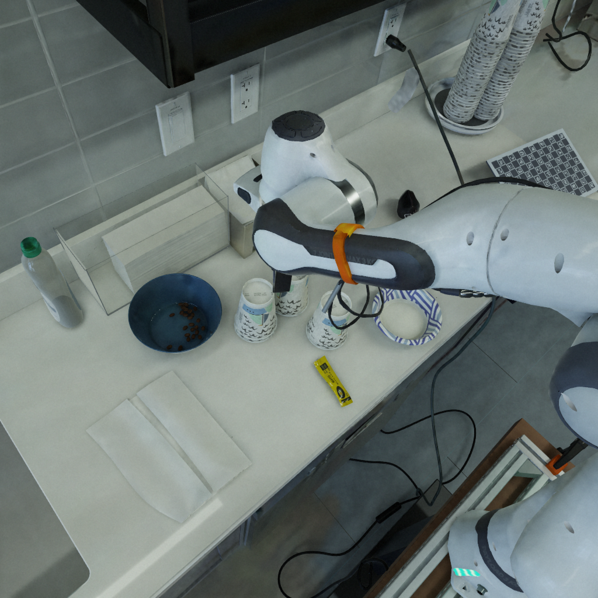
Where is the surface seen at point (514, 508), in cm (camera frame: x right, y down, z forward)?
(33.2, 32.3, 76.1)

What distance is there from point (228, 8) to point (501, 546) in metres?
0.81

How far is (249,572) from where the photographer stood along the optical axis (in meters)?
1.54

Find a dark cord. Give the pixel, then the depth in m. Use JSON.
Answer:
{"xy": [410, 75], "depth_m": 1.192}

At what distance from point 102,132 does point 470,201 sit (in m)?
0.65

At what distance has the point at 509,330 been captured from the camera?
2.12m

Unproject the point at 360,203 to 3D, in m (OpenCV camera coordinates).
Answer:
(0.079, -0.123, 0.636)

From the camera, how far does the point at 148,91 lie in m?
0.85

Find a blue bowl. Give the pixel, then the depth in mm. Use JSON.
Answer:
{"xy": [161, 326], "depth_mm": 995}

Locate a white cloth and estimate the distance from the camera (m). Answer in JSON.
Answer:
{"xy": [152, 461], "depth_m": 0.860}

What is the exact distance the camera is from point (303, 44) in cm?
102.7

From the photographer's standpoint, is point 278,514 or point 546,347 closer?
point 278,514

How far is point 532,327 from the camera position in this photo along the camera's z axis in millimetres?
2139

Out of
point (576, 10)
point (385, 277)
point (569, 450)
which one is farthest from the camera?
point (576, 10)

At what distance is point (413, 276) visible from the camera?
1.632 ft

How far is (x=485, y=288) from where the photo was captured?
0.48 m

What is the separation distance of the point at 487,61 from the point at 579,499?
109.8 centimetres

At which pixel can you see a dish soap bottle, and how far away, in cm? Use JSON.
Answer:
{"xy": [44, 268], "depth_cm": 83.1}

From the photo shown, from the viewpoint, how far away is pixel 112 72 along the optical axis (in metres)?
0.78

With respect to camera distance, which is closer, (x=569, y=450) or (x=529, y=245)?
(x=529, y=245)

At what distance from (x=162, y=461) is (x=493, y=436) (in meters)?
1.42
